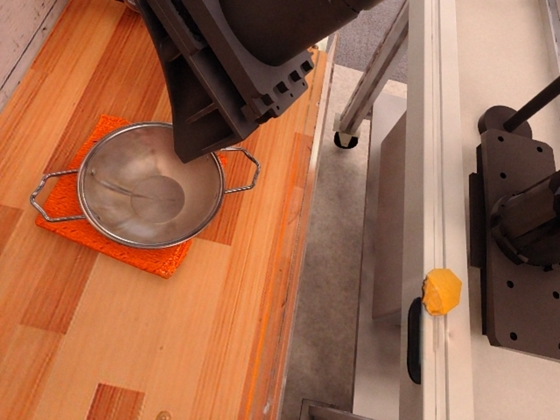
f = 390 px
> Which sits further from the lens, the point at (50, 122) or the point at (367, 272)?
The point at (367, 272).
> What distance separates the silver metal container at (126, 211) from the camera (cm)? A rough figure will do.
28 cm.
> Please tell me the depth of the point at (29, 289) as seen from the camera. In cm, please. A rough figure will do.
26 cm.
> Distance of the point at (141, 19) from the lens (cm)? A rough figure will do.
37 cm.
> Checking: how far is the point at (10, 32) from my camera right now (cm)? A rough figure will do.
29 cm.
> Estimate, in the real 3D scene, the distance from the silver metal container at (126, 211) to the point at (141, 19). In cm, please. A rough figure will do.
20 cm.
